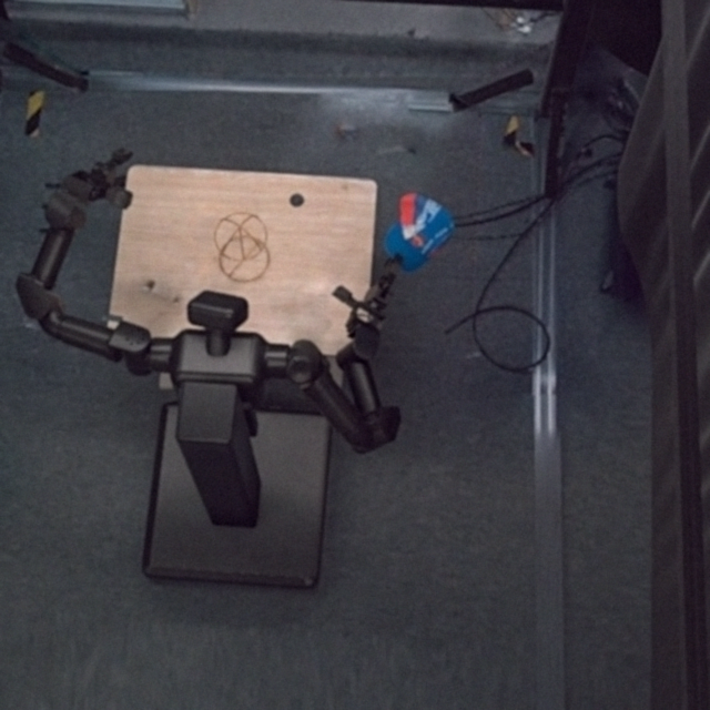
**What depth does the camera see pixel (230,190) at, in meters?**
About 4.7 meters.

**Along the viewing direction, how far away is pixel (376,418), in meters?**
About 4.2 meters.

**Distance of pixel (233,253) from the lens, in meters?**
About 4.6 meters.

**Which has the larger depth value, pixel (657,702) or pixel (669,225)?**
Pixel (657,702).

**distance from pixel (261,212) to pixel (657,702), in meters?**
About 2.0 meters.

